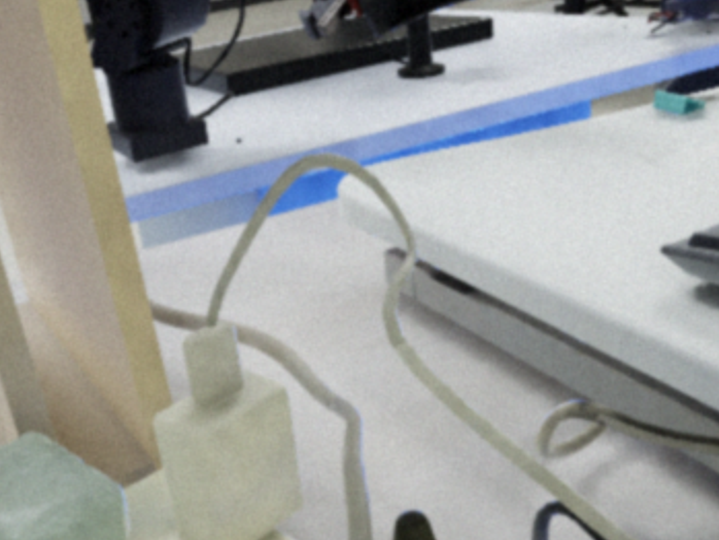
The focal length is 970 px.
Seen from the camera, of the spot at pixel [186, 73] and the white charger @ [217, 456] the further one is the spot at pixel [186, 73].
Of the spot at pixel [645, 468] and the spot at pixel [209, 394], the one sitting further away is the spot at pixel [645, 468].
The spot at pixel [536, 400] appears at a camera distance of 41.1 centimeters.
Measured from the camera, the farther of the spot at pixel [699, 99] and the spot at pixel [316, 470] is the spot at pixel [699, 99].
The photo places the spot at pixel [443, 470] at a depth of 36.7 centimeters.
A straight line from the spot at pixel [186, 73] to the white charger @ [217, 456] would be 57.5 centimeters long.
